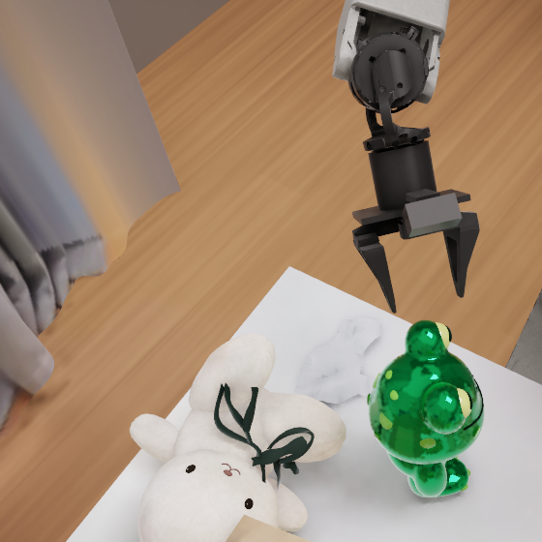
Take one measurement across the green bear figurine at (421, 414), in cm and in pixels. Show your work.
Actual size ≈ 11.6 cm
Edges: (376, 438), (478, 386)
Size in the image = sqrt((478 - 376)^2 + (438 - 386)^2) = 114 px
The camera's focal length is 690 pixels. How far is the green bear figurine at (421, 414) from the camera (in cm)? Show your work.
Distance from the camera = focal length * actual size / size in the image = 690 * 11.6 / 114 = 70.2 cm
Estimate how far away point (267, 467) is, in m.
0.829
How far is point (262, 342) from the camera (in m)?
0.797
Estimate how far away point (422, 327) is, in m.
0.672
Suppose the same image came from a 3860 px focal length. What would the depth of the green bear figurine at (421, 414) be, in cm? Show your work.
Distance from the camera = focal length * actual size / size in the image = 3860 * 11.6 / 114 = 392.8 cm
